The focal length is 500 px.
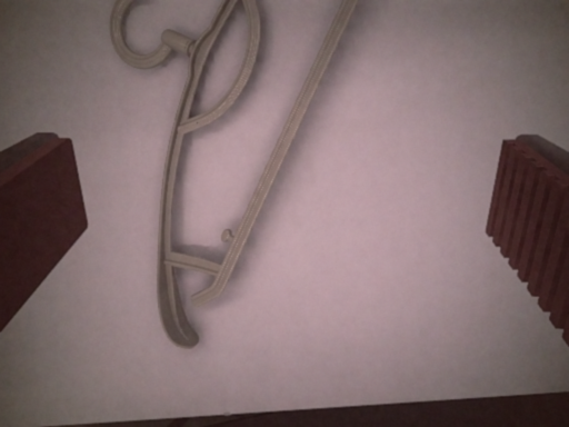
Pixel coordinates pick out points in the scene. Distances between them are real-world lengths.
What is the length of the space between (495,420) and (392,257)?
0.421m

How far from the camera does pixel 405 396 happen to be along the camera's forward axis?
1.175 feet

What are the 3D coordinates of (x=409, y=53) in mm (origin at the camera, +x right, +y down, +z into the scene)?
(85, -108, 338)

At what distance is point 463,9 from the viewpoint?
32.6cm

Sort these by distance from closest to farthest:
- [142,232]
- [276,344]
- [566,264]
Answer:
[566,264]
[276,344]
[142,232]

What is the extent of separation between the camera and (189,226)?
15.72 inches

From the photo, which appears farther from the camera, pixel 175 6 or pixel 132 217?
pixel 132 217

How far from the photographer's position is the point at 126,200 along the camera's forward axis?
41.5cm

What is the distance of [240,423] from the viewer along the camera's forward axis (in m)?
0.753

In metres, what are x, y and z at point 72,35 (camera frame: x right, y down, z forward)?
(-0.177, -0.149, 0.418)

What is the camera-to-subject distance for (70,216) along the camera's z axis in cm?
9.4

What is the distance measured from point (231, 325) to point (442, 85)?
0.776ft

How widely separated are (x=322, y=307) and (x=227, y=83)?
0.183m

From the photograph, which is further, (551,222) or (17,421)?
(17,421)

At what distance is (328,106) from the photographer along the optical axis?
35.8 centimetres

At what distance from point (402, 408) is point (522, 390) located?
37.3 cm

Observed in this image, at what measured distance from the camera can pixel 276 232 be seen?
378 mm
